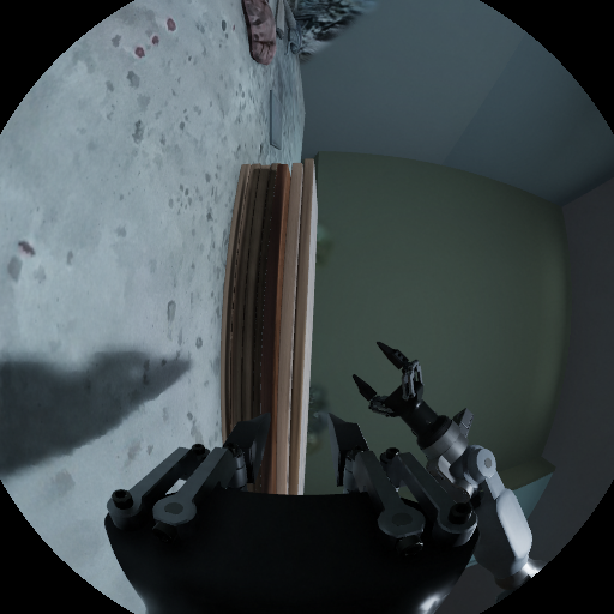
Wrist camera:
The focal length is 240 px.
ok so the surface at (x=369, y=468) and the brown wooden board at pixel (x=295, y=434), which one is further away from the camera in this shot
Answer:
The brown wooden board at pixel (x=295, y=434) sits farther back.
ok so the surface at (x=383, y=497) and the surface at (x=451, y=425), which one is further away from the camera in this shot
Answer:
The surface at (x=451, y=425) sits farther back.
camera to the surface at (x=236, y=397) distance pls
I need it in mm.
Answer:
Approximately 277 millimeters.
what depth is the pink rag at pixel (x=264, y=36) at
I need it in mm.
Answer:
206 millimeters or so.
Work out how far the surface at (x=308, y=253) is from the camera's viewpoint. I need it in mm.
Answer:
302 millimeters, roughly.
